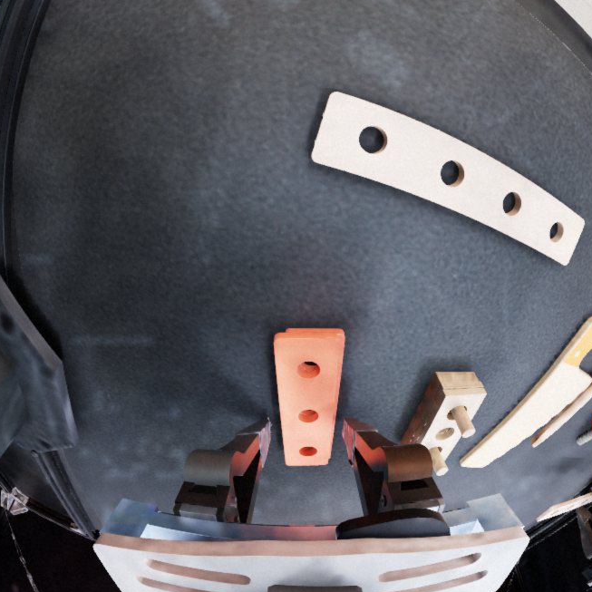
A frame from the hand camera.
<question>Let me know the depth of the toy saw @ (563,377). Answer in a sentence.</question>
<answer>I'd estimate 167 mm.</answer>
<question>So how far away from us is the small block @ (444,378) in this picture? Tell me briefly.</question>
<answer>Looks like 163 mm.</answer>
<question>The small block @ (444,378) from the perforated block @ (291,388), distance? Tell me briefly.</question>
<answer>Close to 88 mm.</answer>
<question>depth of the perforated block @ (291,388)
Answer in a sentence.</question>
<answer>I'd say 158 mm.</answer>
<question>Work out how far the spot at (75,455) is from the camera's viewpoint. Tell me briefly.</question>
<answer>Looks like 228 mm.</answer>
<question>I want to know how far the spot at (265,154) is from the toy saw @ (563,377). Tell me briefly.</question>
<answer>About 244 mm.</answer>
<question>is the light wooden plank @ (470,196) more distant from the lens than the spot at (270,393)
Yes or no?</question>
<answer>No.</answer>
